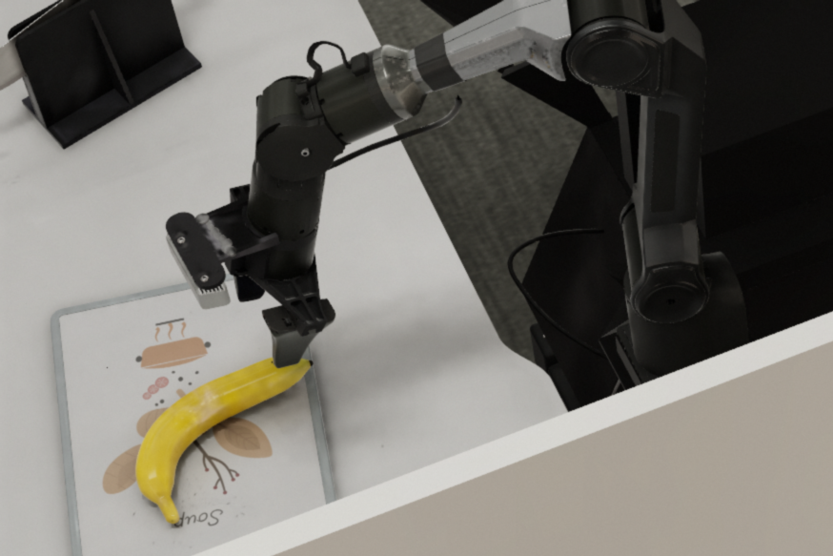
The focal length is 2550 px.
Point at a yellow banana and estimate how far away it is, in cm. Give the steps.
Position in the image: (197, 421)
Edge pixels: (144, 496), (261, 360)
Size in pixels = √((261 − 144)² + (496 − 360)²) = 179 px
Physical size ≈ 15.4 cm
Depth = focal length × physical size / size in pixels = 2550 × 15.4 / 179 = 219.4 cm
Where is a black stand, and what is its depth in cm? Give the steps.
Position in the image: (125, 42)
Edge pixels: (23, 103), (175, 13)
Size in pixels = √((175 − 23)² + (103 − 13)²) = 177 px
Physical size ≈ 17.2 cm
Depth = focal length × physical size / size in pixels = 2550 × 17.2 / 177 = 247.8 cm
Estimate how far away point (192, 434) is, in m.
2.17
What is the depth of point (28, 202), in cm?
239.3
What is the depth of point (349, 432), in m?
2.19
